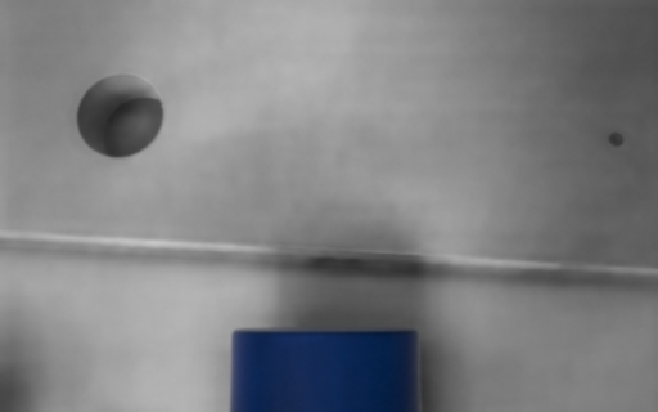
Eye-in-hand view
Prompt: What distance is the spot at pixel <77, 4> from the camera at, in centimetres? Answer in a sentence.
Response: The camera sees the spot at pixel <77, 4> at a depth of 13 cm.

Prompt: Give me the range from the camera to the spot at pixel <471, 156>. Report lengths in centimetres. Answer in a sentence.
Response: Seen from the camera, the spot at pixel <471, 156> lies at a depth of 12 cm.

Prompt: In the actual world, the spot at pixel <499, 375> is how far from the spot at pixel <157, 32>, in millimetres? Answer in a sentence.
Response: The vector from the spot at pixel <499, 375> to the spot at pixel <157, 32> has a length of 97 mm.

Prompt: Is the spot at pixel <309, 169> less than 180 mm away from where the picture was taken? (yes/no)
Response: Yes.

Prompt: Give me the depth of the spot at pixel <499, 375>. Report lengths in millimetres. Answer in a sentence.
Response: In camera coordinates, the spot at pixel <499, 375> has a depth of 127 mm.

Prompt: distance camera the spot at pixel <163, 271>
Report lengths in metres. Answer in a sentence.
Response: Measured from the camera, the spot at pixel <163, 271> is 0.13 m away.

